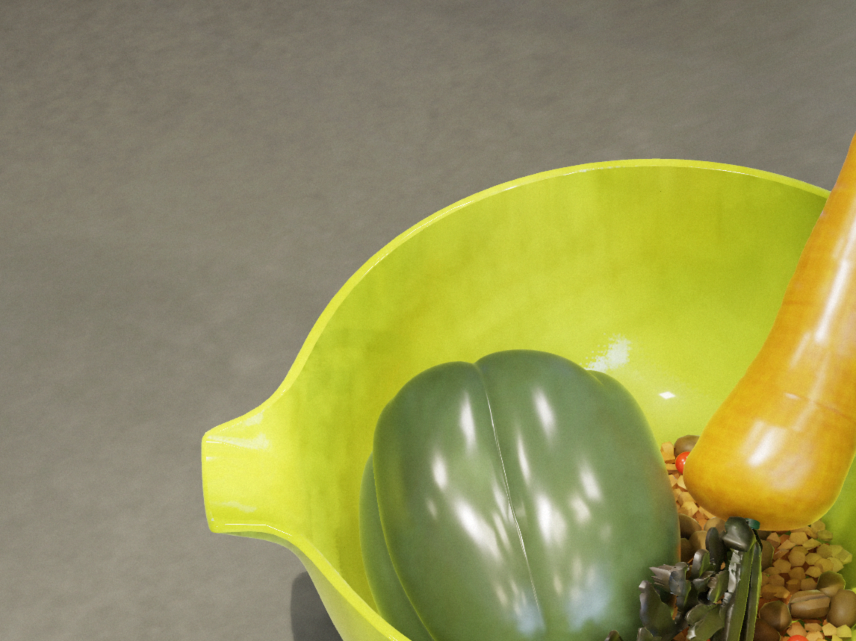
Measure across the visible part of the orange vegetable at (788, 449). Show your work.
Actual size: about 3.7 cm
Endpoints: (713, 413), (846, 477)
Size in pixels = sqrt((846 - 713)^2 + (477 - 413)^2) = 148 px
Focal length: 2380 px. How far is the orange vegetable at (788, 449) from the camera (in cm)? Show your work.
Depth = focal length * actual size / size in pixels = 2380 * 3.7 / 148 = 59.5 cm
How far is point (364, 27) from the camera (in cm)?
83.8
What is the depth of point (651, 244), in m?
0.669
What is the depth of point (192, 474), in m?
0.711
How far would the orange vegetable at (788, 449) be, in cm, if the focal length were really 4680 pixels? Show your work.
Depth = focal length * actual size / size in pixels = 4680 * 3.7 / 148 = 117.0 cm
